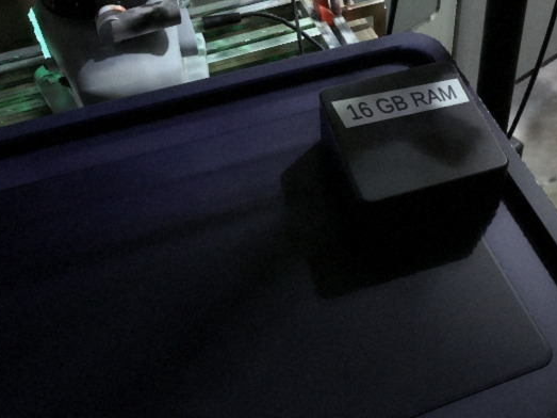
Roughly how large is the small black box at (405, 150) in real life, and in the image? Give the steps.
True span ≈ 12.0 cm
Edges: (333, 171), (489, 127)
Span in pixels = √((489 − 333)² + (171 − 127)²) = 162 px
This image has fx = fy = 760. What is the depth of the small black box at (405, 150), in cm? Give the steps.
Distance = focal length × true span / span in pixels = 760 × 12.0 / 162 = 56.3 cm
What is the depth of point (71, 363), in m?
0.489
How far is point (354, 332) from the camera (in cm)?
50.5
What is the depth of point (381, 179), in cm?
52.4
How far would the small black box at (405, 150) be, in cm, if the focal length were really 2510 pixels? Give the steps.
Distance = focal length × true span / span in pixels = 2510 × 12.0 / 162 = 185.9 cm
